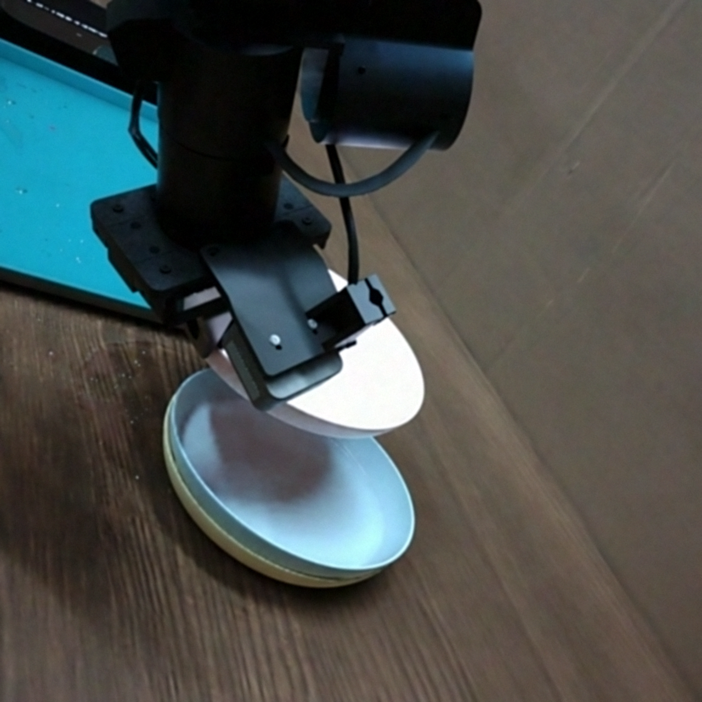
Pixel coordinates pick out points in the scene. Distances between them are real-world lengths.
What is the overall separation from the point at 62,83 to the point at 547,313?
0.579 m

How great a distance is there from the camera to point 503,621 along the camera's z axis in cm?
56.7

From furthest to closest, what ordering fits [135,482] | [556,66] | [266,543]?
[556,66]
[135,482]
[266,543]

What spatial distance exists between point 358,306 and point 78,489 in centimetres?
21.7

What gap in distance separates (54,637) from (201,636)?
0.078 m

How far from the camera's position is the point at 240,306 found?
0.338 metres

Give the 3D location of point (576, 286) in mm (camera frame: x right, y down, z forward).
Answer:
(234, -67, 808)

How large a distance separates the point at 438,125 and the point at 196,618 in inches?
11.24

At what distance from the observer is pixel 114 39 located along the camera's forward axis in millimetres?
292

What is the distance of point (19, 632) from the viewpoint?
0.363 m

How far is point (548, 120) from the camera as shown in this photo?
888mm

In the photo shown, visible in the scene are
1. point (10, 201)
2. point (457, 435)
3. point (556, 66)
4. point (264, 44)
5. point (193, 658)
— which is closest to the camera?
point (264, 44)

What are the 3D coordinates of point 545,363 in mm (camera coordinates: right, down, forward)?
(205, 13, 818)

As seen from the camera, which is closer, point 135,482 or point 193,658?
point 193,658

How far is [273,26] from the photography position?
0.299 m

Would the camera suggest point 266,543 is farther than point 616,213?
No

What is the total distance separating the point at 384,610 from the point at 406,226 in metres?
0.645

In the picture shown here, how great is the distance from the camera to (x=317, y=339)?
349 mm

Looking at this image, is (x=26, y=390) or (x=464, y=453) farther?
(x=464, y=453)

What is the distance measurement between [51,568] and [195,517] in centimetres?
8.8

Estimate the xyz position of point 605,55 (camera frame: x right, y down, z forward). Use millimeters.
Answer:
(275, -320, 842)

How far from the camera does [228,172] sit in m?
0.328

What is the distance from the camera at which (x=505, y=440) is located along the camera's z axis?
0.792 metres
